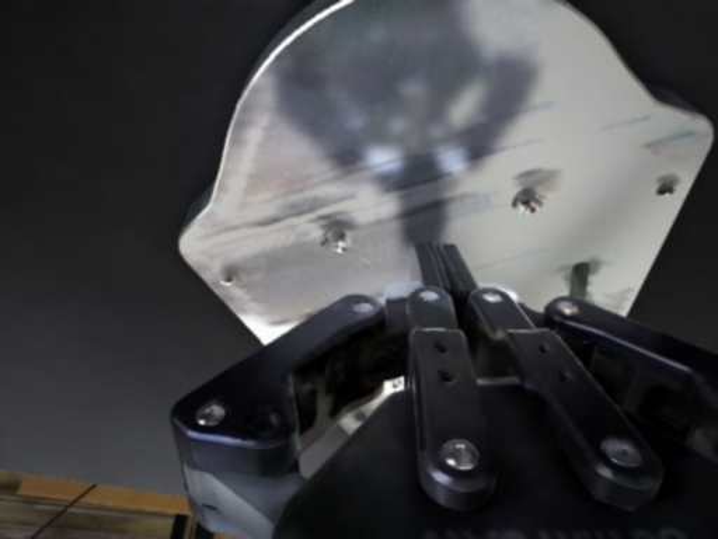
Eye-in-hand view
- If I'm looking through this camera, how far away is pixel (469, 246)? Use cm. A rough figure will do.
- 18 cm.
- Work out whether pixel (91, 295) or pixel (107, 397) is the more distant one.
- Pixel (107, 397).
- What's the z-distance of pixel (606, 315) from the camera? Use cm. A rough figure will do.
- 12 cm.
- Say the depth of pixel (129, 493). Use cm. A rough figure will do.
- 114 cm.
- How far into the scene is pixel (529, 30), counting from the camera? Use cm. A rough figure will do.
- 13 cm.
